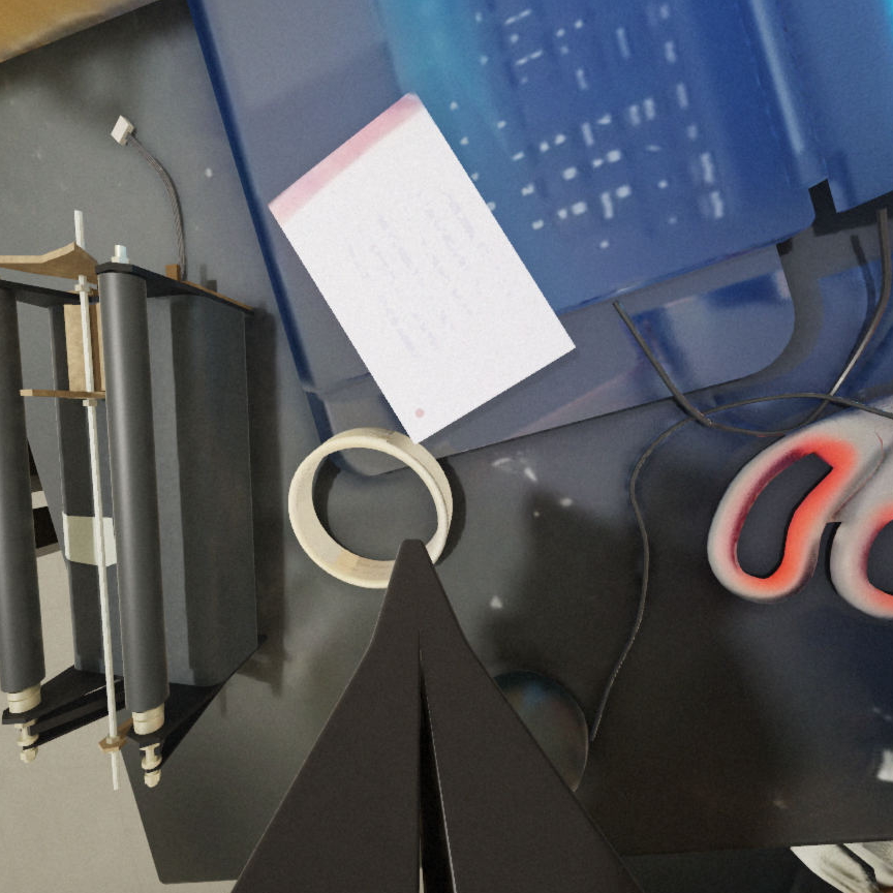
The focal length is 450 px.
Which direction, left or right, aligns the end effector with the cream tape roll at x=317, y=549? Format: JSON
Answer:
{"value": "left"}
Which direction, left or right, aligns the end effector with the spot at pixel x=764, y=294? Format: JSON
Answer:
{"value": "right"}
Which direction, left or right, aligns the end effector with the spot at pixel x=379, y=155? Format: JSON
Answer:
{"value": "left"}
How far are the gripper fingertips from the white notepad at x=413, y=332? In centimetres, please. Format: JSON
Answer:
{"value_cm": 13.1}
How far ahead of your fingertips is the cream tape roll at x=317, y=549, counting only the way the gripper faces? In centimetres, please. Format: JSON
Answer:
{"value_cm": 9.2}
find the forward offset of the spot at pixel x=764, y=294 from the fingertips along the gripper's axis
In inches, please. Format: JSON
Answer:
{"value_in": 5.2}
